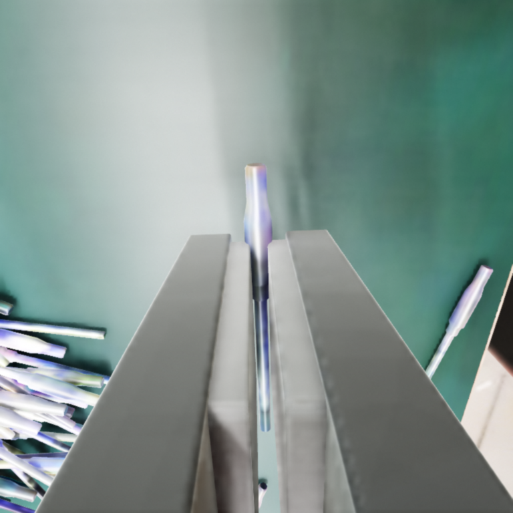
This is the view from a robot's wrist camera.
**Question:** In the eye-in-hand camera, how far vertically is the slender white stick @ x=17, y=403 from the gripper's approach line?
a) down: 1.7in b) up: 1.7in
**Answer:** a

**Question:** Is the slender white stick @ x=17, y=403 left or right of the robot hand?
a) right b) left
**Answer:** b

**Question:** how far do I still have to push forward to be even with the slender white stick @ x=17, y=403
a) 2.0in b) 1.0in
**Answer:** b

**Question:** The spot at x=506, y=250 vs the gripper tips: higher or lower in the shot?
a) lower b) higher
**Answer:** b

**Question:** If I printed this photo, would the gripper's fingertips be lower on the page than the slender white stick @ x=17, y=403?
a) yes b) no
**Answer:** b

